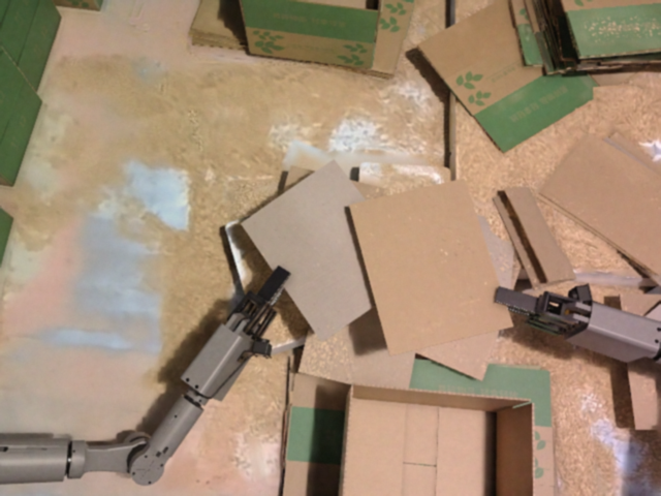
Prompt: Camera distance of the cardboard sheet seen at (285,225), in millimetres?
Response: approx. 966 mm

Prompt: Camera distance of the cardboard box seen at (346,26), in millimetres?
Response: approx. 1142 mm

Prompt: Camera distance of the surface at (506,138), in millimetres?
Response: approx. 1156 mm

